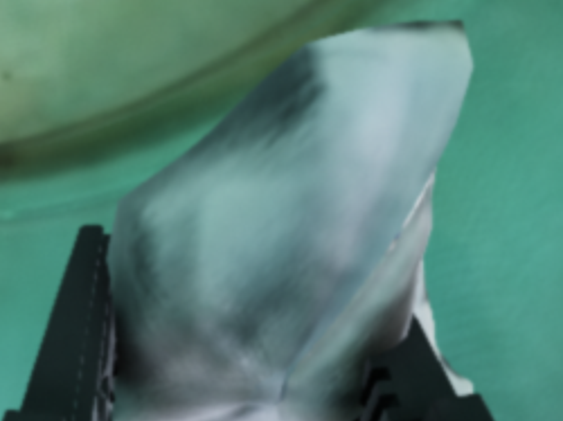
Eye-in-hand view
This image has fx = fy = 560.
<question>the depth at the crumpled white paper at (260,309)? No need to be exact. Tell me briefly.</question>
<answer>Its depth is about 6 cm.</answer>
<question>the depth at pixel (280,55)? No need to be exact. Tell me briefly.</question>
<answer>Its depth is about 24 cm.</answer>
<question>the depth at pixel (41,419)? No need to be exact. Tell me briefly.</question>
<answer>Its depth is about 5 cm.</answer>
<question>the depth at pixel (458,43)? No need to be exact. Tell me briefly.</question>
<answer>Its depth is about 7 cm.</answer>
